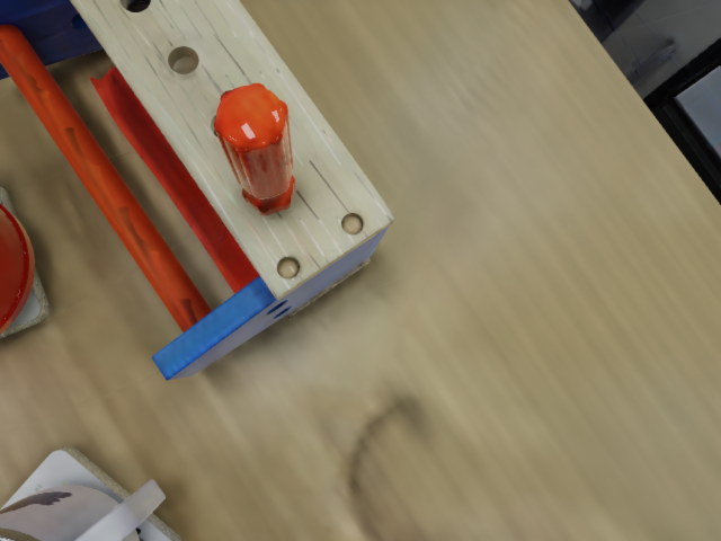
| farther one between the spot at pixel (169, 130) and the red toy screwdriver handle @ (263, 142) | spot at pixel (169, 130) |
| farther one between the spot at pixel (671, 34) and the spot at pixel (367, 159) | spot at pixel (671, 34) |
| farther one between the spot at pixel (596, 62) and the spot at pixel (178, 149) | spot at pixel (596, 62) |
